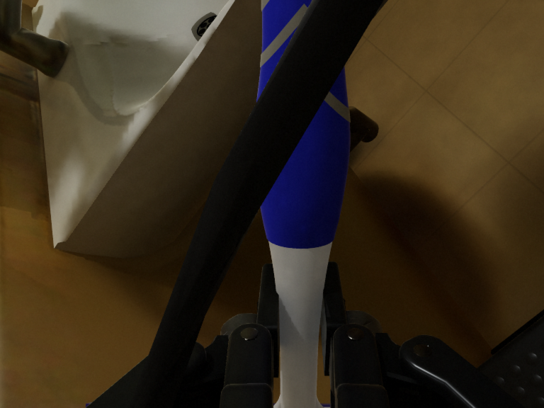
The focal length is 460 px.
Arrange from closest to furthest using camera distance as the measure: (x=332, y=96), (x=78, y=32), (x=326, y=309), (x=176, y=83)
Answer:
(x=332, y=96) → (x=326, y=309) → (x=176, y=83) → (x=78, y=32)

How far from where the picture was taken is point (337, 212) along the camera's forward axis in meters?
0.142

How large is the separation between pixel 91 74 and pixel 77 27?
116mm

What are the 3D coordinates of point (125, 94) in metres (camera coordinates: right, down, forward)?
(-0.138, -0.103, 0.441)

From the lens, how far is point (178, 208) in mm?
423

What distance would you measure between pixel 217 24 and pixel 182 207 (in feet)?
0.571

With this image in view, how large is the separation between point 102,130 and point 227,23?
144 millimetres

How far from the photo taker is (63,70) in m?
0.510

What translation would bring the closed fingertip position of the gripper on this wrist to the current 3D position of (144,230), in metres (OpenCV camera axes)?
(-0.125, -0.007, 0.238)

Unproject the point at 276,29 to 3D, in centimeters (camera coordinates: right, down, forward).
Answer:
(0.1, -4.6, 12.1)

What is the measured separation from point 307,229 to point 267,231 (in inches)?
0.56

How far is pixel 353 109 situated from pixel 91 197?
486 mm

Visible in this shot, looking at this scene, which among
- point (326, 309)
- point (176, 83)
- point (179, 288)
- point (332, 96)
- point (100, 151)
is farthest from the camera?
point (100, 151)

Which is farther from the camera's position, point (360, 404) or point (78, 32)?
point (78, 32)

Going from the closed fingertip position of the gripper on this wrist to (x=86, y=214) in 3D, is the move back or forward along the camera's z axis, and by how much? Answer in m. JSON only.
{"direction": "forward", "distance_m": 0.198}

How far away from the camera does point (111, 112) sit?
1.303 ft

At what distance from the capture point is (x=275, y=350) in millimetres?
145

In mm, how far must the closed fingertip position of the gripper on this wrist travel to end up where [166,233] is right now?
290

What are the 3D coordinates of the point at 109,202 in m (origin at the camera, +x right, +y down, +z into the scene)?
(-0.130, -0.001, 0.376)

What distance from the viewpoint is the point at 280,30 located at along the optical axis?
0.121 meters

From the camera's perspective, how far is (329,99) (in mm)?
126

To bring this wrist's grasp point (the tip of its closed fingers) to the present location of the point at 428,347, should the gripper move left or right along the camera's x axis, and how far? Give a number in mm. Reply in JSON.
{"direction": "right", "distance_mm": 33}

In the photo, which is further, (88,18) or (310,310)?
(88,18)

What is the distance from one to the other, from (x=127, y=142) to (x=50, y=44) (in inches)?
9.54

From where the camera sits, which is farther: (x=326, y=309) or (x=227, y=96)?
(x=227, y=96)

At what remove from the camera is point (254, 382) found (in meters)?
0.117

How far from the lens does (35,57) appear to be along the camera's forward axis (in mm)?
504
